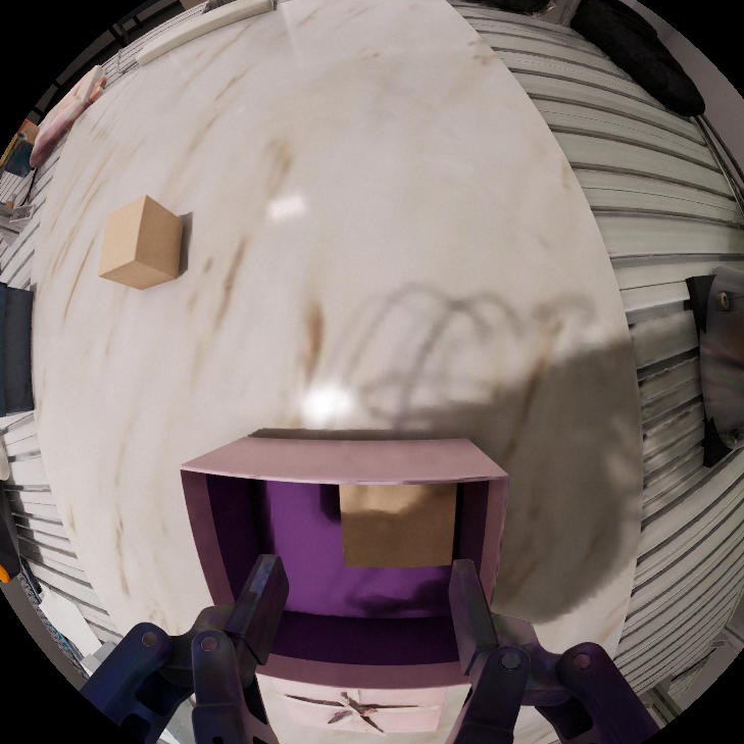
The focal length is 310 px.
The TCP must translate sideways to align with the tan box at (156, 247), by 147 mm left.
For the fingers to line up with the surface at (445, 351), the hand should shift 41 mm right.
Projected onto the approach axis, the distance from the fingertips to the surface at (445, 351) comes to 97 mm.
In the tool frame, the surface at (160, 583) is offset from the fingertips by 205 mm left, 136 mm down and 54 mm forward.
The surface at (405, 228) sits 183 mm from the gripper's fingertips.
